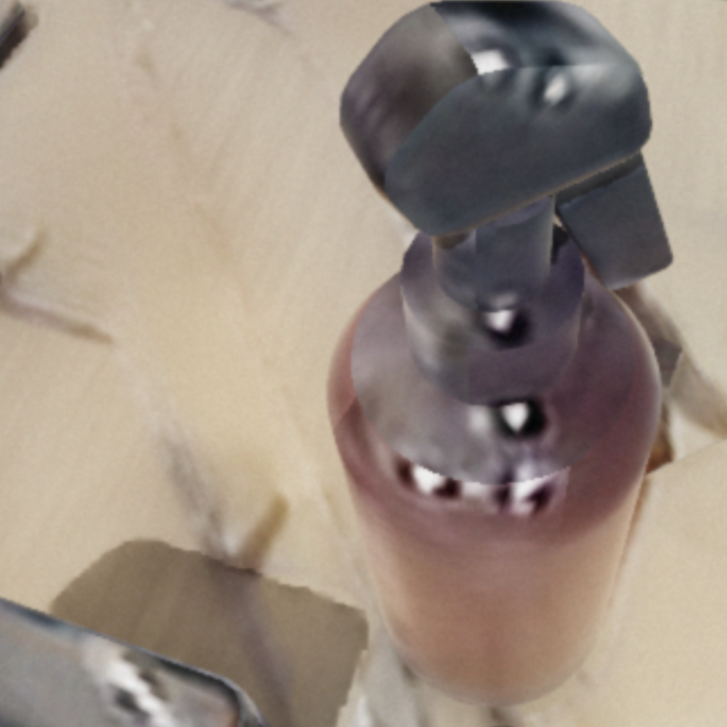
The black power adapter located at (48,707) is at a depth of 19 cm.
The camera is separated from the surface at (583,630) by 22 cm.
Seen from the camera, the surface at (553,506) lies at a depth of 16 cm.
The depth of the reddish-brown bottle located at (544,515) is 16 cm.
